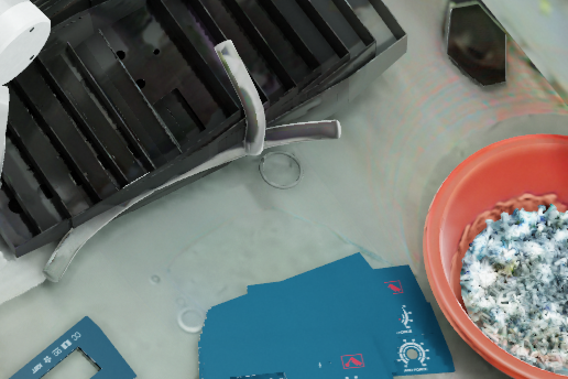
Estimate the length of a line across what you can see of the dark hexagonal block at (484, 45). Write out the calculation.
Actual size ≈ 5.1 cm
Endpoints: (446, 45), (506, 45)
Size in pixels = 506 − 446 = 60 px
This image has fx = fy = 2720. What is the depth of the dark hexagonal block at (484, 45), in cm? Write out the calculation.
Distance from the camera = focal length × actual size / size in pixels = 2720 × 5.1 / 60 = 231.2 cm
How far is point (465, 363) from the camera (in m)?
2.109
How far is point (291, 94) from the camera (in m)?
2.125
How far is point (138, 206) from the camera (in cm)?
211.4
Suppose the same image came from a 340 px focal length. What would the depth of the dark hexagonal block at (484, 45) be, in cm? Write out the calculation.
Distance from the camera = focal length × actual size / size in pixels = 340 × 5.1 / 60 = 28.9 cm
